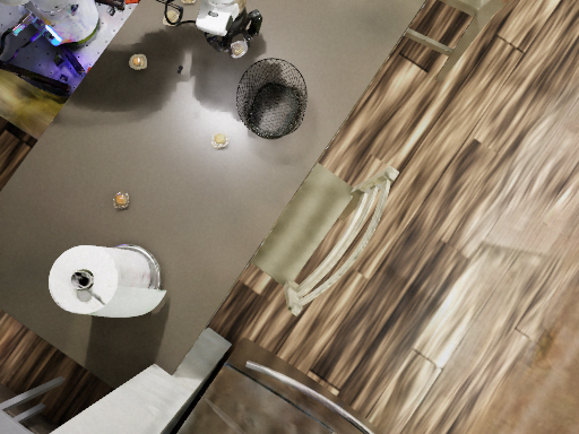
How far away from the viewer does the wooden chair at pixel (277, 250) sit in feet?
6 feet
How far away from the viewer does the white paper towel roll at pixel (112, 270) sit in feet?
4 feet
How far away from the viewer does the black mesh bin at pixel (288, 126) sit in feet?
5 feet
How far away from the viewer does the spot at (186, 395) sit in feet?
4 feet
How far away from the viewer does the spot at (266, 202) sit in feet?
5 feet
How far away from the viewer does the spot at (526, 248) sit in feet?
8 feet
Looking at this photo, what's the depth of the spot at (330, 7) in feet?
5 feet
